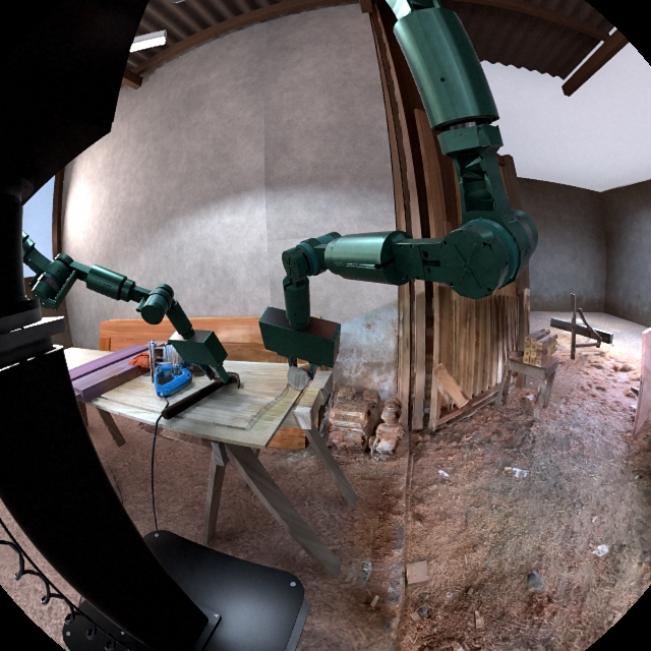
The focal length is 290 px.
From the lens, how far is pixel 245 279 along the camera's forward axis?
1.759 m

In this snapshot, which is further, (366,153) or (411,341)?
(411,341)

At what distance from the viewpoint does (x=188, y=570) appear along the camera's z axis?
17.82 inches

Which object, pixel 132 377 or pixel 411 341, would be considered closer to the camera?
pixel 132 377

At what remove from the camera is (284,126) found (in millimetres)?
1488

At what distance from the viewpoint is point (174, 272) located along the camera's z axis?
1.873 metres

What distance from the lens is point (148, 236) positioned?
6.134 ft

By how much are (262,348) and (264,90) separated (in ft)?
5.699

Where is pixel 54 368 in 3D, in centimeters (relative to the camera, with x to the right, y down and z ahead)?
(-26.7, 4.3, 19.0)

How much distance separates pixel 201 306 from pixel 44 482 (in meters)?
1.845

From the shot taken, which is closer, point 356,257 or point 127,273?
point 356,257

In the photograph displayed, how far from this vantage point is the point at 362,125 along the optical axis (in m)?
1.395

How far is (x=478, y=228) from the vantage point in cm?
20.3

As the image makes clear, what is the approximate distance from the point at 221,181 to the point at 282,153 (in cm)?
45.5

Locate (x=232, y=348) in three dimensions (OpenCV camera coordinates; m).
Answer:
(-0.574, 0.141, 1.703)

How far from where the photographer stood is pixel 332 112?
4.624 ft

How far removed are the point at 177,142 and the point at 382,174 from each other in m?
1.547

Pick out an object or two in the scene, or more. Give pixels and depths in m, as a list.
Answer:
- purple board (93, 381): 0.706 m
- lumpy brown clutter (392, 433): 1.416 m
- pinkish wood offcut (420, 576): 0.726 m
